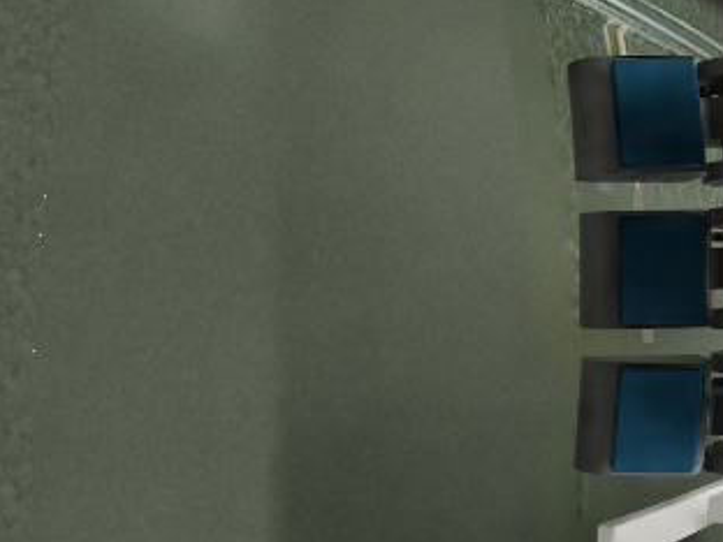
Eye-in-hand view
Q: Of the spot at pixel (480, 293) and the spot at pixel (151, 499), which lies nearer to the camera?
A: spot at pixel (151, 499)
Q: Determine whether the spot at pixel (434, 135) is positioned at a distance of less than 290 mm from the camera. (Y/N)
A: N
Q: Depth estimate for the spot at pixel (643, 485), please. [mm] Digits only.
A: 821
Q: Work out how far the spot at pixel (633, 540) is from the camera's viewpoint. [mm] Digits only.
A: 751
Q: Please tell me the depth of the spot at pixel (575, 506) as seen from the camera. [mm] Digits only.
A: 741
Q: Quick check: how far is the spot at pixel (434, 135) from the spot at pixel (151, 499) (mm)? Digits only.
A: 455
Q: What's the range from the camera to the spot at pixel (450, 191) (mm)? Digits only.
A: 697
